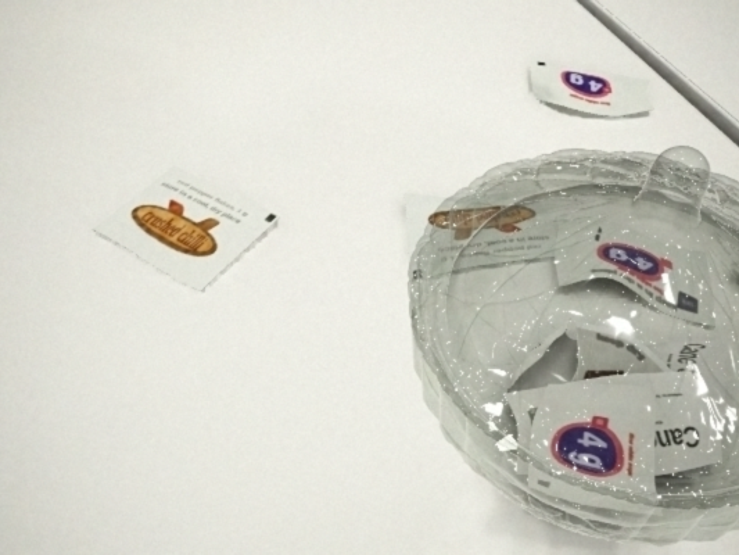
**Depth to the clear lid at (596, 339), please. Measure in centimetres. No need to be exact. Answer in a sentence.**
That's 19 centimeters.

**The small packet at (598, 96) and point (262, 487): which one is nearer to the camera? Answer in a sentence.**
Point (262, 487) is closer to the camera.

**Is point (476, 175) further back in the scene than point (395, 421)?**
yes

**How far away from the viewer does point (506, 3) sit in centimetres? No need to be exact. Answer in a sentence.**
The depth is 44 centimeters.

**I want to know how far the small packet at (598, 96) is from the clear lid at (596, 339). Measure in centimetres. No need to be exact. Tell me briefly.**
Roughly 22 centimeters in a straight line.

**Which is further into the scene, point (591, 117) or point (144, 498)? Answer in a sentence.**
Point (591, 117) sits farther back.

**How far away does point (51, 96) sit from the point where this was shot in centimetres? No need to be exact. Tell me briefly.**
Estimated at 38 centimeters.

**Straight-line distance, point (144, 498) to point (262, 487) in centimetres? No need to be exact. Tell me briefly.**
Approximately 4 centimeters.

